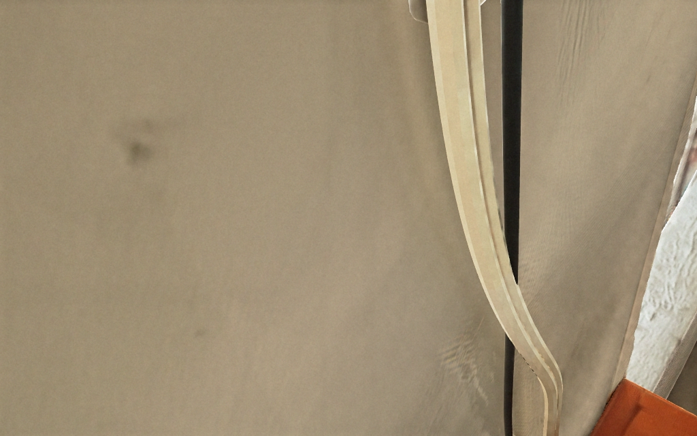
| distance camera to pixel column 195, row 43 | 75 millimeters |
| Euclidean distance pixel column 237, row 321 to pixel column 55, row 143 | 44 millimeters |
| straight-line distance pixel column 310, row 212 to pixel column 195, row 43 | 37 millimeters |
